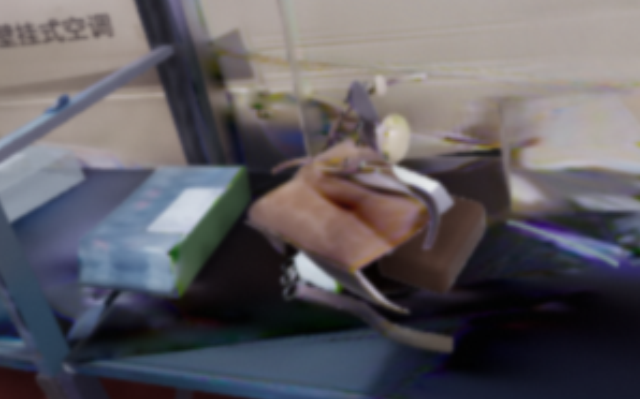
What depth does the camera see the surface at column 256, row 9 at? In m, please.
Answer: 0.76 metres or so.
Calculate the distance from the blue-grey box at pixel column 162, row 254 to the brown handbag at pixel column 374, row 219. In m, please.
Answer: Somewhere around 0.27 metres.
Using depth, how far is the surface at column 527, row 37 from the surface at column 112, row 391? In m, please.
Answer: About 1.46 metres, straight-line.
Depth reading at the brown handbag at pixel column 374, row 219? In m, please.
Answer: It's about 0.59 metres away.
